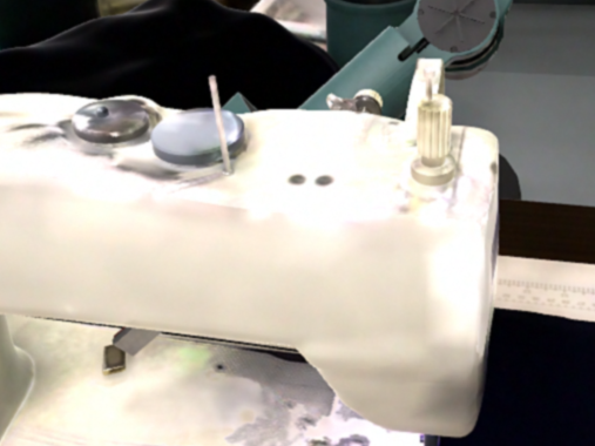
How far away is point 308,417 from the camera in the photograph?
0.540 meters

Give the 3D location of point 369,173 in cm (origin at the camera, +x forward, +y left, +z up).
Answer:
(35.6, -2.9, 2.1)

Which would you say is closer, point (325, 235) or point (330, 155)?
point (325, 235)

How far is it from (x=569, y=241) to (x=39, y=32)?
1363 millimetres

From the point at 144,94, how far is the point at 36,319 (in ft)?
1.438

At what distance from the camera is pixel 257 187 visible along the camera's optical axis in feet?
1.173

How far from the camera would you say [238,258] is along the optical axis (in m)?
0.361

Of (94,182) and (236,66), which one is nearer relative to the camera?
(94,182)

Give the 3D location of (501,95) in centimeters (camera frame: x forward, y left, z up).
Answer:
(233.0, -55.2, 34.4)

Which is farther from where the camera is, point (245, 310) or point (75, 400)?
point (75, 400)

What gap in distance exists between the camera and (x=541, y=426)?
51.4 cm

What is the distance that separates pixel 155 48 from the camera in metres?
1.099

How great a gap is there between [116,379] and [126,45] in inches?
25.00

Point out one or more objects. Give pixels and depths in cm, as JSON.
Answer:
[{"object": "ribbed sewing machine knob", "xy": [433, 170], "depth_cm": 34.2}]

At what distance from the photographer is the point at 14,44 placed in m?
2.018

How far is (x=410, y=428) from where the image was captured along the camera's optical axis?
16.52 inches

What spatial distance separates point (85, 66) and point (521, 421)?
0.740 m

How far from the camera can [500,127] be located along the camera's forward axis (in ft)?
7.231
